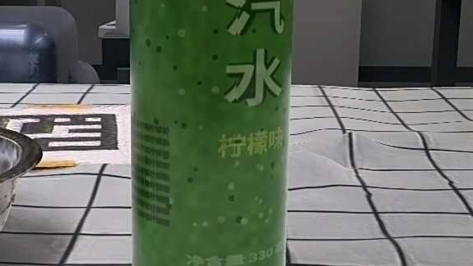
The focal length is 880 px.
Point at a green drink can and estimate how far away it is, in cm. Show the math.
Location: (218, 215)
Endpoints: (130, 124), (289, 124)
Size in the image = 289 - 130 = 159 px
Physical size ≈ 5.4 cm
Depth = focal length × physical size / size in the image = 880 × 5.4 / 159 = 29.9 cm
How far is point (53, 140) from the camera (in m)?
0.548
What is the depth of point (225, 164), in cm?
28.9
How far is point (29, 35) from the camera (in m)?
0.899
